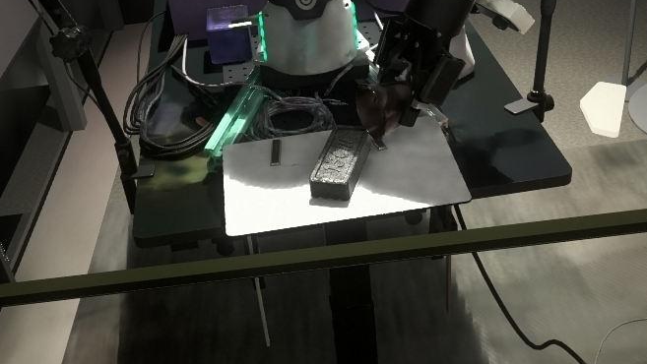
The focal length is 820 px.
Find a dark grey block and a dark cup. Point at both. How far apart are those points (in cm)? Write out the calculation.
Dark grey block: pixel (341, 169), depth: about 101.2 cm
Dark cup: pixel (379, 120), depth: about 105.9 cm
Gap in the image plane: about 8.3 cm
Depth gap = 105.9 - 101.2 = 4.7 cm
Distance = sqrt(gap in the image plane^2 + depth gap^2) = sqrt(8.3^2 + 4.7^2) = 9.5 cm
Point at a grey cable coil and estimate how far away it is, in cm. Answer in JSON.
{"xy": [276, 108], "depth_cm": 127.0}
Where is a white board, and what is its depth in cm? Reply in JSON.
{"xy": [263, 189], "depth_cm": 104.0}
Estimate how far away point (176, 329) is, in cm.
203.1
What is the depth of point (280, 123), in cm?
125.6
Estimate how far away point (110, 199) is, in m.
2.556
